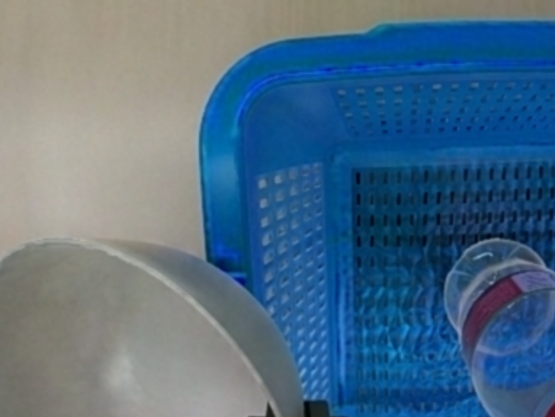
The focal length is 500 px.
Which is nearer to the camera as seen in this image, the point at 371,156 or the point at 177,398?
the point at 177,398

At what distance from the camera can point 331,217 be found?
280mm

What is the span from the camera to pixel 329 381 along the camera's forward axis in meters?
0.29

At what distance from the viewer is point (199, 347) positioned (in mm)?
171

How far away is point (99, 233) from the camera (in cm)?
31.9

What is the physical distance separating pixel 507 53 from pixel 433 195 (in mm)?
122

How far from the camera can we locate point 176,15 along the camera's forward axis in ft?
0.94

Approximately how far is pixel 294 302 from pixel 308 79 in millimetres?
109

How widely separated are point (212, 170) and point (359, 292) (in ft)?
0.46

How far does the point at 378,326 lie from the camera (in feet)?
0.94

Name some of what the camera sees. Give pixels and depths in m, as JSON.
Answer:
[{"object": "blue basket", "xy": [262, 106], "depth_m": 0.185}]

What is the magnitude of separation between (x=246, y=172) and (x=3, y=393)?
0.12 m

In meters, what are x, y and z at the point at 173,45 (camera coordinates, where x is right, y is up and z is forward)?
(-0.064, 0.099, 0.290)

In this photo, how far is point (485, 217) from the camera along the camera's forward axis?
0.864ft

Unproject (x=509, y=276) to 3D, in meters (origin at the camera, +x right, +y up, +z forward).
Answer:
(0.096, -0.030, 0.191)

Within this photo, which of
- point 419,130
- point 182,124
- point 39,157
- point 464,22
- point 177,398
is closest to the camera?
point 464,22

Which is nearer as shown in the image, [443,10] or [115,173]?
[443,10]

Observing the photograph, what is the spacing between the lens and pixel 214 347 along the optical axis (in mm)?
169
